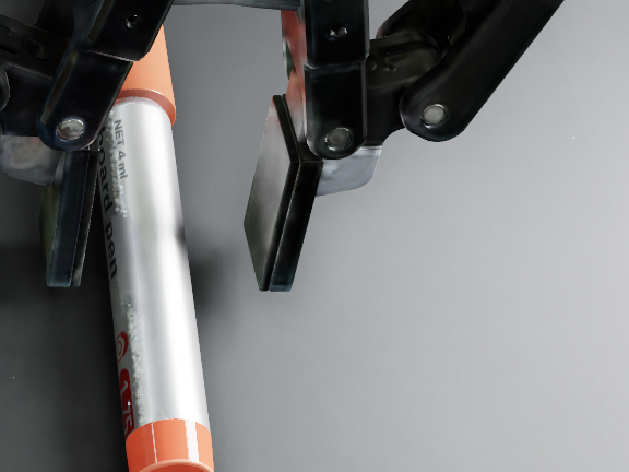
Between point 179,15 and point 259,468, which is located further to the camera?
point 179,15

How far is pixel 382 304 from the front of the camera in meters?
0.484

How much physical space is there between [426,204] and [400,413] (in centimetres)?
5.8

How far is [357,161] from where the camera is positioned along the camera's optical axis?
448mm

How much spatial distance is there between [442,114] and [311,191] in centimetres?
3.2

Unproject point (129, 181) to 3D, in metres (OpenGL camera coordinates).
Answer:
(-0.038, 0.011, -0.466)

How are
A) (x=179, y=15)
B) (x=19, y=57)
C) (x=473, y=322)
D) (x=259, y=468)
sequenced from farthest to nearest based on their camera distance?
(x=179, y=15)
(x=473, y=322)
(x=259, y=468)
(x=19, y=57)

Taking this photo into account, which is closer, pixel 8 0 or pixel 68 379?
pixel 68 379

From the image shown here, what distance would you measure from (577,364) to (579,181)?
5.3 cm

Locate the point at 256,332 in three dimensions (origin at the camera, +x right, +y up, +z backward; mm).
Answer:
(-12, -20, -471)

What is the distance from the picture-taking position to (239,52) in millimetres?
519

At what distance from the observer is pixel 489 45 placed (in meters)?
0.427

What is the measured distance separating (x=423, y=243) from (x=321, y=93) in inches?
3.11

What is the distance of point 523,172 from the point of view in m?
0.518

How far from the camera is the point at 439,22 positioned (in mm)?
450

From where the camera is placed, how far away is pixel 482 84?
1.422ft

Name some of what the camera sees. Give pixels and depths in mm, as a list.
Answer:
- marker pen [152,327]: 444 mm

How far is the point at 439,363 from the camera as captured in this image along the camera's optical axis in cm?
47.8
